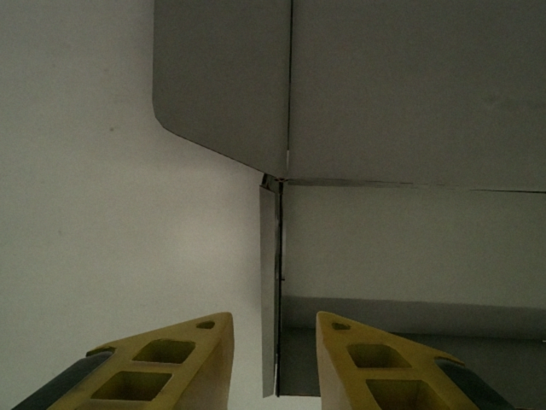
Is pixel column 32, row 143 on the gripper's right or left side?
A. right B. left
B

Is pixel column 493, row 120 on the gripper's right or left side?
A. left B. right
B

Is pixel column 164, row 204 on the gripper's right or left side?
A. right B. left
B

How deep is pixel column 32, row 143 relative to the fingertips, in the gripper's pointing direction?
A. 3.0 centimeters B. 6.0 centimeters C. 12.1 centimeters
B

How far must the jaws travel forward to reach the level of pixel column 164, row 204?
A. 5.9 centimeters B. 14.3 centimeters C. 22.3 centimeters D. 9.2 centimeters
A

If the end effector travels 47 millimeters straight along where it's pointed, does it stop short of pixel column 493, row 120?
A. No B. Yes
A

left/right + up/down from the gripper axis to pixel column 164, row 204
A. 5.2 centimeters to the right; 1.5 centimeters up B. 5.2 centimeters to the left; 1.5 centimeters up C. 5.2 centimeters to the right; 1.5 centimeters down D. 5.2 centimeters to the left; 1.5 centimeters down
B

